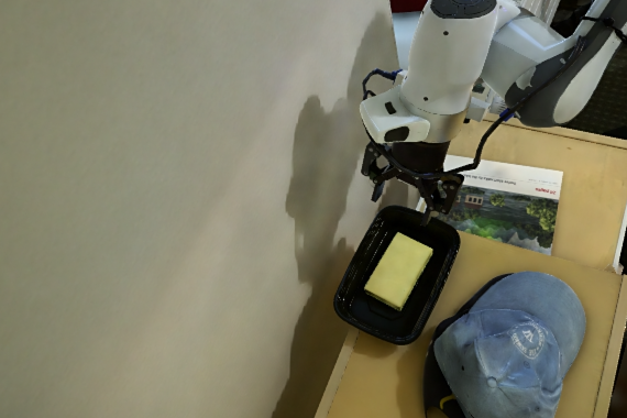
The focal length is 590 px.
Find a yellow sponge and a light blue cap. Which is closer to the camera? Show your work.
Yellow sponge: pixel (389, 272), depth ~ 96.9 cm
Light blue cap: pixel (509, 387), depth ~ 76.7 cm
Compare the depths: 76.7 < 96.9
Closer: light blue cap
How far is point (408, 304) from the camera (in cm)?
96.4
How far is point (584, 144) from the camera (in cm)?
108.2
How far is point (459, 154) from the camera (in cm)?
112.6
